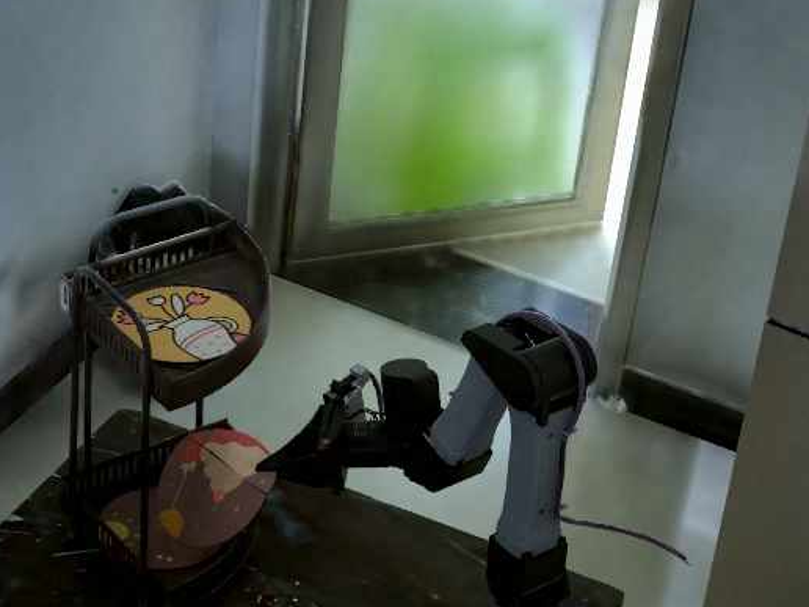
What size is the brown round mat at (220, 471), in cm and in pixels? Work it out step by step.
Real size ~ 15.1 cm
Edge pixels: (183, 542), (241, 433)
Size in pixels = sqrt((241 - 183)**2 + (542 - 433)**2) = 123 px
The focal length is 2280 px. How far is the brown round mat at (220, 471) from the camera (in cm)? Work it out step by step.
Depth = focal length * real size / size in pixels = 2280 * 15.1 / 123 = 279.9 cm
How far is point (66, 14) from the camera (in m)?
3.799
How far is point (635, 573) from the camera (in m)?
3.915
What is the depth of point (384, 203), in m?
4.605
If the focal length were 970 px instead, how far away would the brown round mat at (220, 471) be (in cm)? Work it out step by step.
Depth = focal length * real size / size in pixels = 970 * 15.1 / 123 = 119.1 cm
